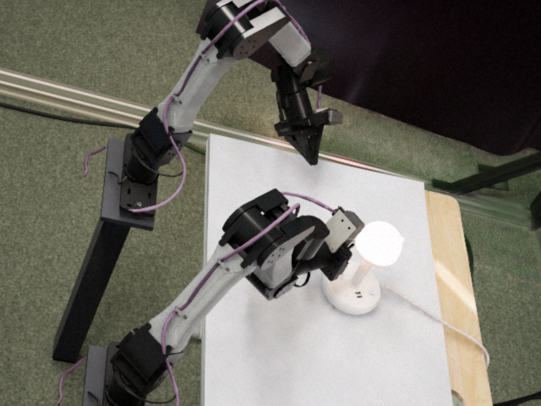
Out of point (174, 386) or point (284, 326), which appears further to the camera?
point (284, 326)

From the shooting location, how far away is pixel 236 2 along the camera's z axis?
6.754 feet

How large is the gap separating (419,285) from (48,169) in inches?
45.49

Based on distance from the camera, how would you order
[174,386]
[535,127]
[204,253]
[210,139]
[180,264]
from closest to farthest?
[174,386] < [204,253] < [210,139] < [180,264] < [535,127]

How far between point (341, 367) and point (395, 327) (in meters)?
0.17

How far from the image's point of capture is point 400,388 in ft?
7.23

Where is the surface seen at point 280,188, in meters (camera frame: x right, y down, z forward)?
(0.020, -0.031, 2.431)

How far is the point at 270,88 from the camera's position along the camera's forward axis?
3585mm

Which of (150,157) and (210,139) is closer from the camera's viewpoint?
(150,157)

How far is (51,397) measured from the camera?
2.65m

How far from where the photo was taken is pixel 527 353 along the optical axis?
3.24 meters

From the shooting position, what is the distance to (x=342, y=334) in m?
2.24

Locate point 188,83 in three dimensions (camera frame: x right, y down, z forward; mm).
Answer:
(-150, -218, 2114)

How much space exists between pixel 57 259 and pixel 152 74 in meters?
0.78

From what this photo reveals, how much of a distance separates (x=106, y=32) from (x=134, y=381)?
5.993ft

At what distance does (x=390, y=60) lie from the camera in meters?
3.54

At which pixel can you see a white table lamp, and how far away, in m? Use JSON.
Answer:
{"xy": [349, 290], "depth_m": 2.277}

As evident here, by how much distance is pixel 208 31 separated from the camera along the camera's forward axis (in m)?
2.06
